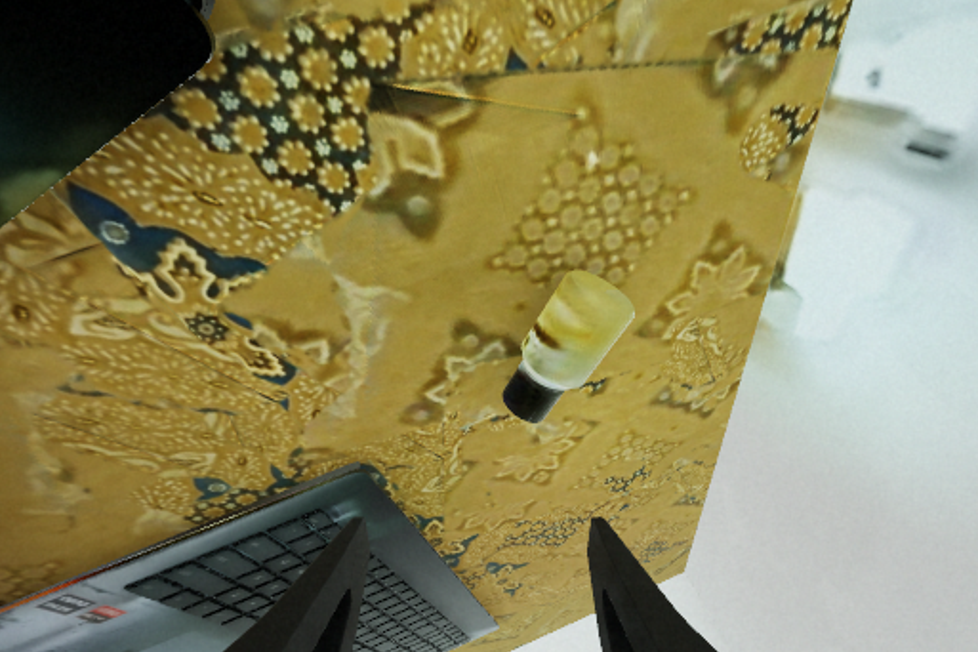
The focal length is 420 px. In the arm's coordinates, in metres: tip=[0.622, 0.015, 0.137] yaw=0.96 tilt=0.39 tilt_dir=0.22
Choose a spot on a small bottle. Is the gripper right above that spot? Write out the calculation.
Small bottle: pixel (567, 365)
Going straight down, the gripper lands at: (422, 324)
Error right in the picture ≈ 0.052 m
Error up in the picture ≈ -0.010 m
Picture right, in the arm's axes = (cos(yaw), sin(yaw)) = (cos(0.96), sin(0.96)) = (0.574, 0.819)
Picture up, in the arm's axes = (-sin(yaw), cos(yaw)) = (-0.819, 0.574)
Move = error right × picture right + error up × picture up = 0.052 × (0.574, 0.819) + (-0.010) × (-0.819, 0.574) = (0.038, 0.037) m
Goal = tip + move = (0.622, 0.015) + (0.038, 0.037) = (0.660, 0.052) m
Length of the move = √(0.038² + 0.037²) = 0.053 m
Lined up (within 0.02 m)? 0.053 ≥ 0.02, so no
